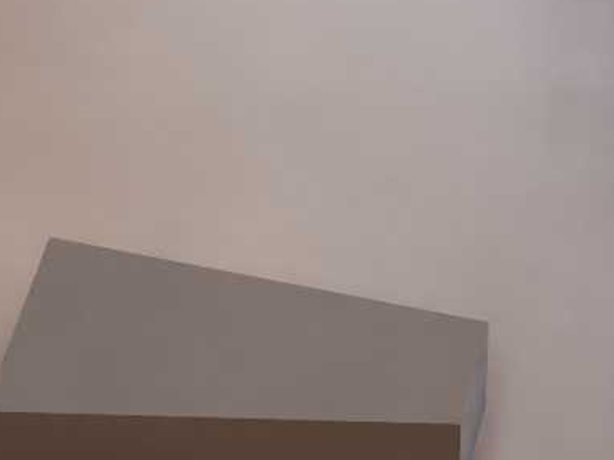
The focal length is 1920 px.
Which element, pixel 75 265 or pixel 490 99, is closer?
pixel 75 265

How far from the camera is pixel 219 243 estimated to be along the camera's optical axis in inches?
27.72

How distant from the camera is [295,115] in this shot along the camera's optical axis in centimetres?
77.3

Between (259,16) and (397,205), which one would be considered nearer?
(397,205)

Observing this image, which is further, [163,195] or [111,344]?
[163,195]

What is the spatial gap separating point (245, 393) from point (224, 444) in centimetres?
1.7

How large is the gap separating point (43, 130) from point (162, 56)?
0.236 ft

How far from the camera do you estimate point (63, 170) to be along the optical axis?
2.410 ft

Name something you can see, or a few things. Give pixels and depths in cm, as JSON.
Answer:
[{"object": "gray tapered block", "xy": [334, 417], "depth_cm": 58.0}]

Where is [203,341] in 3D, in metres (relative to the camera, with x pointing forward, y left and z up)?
(0.605, 0.033, -0.035)

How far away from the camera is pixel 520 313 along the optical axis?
682mm

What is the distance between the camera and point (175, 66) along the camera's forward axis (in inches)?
31.38

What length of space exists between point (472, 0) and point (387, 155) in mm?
130

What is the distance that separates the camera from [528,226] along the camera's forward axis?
2.373 ft

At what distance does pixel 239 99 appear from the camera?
0.780m

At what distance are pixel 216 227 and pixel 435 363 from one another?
0.138m

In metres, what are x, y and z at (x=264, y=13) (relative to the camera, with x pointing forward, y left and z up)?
(0.834, 0.018, 0.094)

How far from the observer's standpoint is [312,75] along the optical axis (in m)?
0.797
